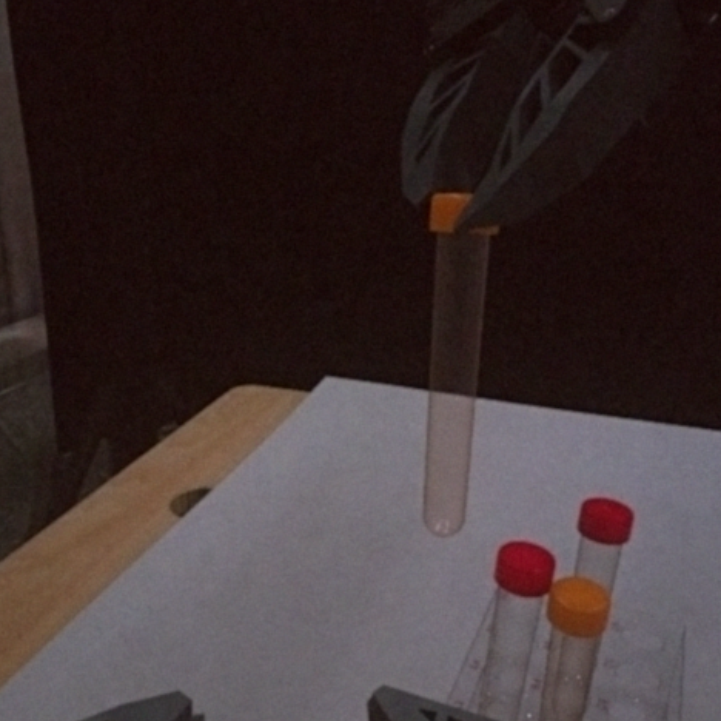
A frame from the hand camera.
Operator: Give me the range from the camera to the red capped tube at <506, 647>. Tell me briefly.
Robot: Depth: 276 mm.
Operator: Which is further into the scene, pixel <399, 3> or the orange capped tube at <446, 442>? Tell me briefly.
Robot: Looks like pixel <399, 3>.
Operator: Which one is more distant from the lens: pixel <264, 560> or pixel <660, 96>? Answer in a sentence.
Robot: The farther one is pixel <264, 560>.
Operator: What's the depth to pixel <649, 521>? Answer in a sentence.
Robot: The camera is 542 mm from pixel <649, 521>.
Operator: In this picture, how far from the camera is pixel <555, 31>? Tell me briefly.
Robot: About 272 mm.
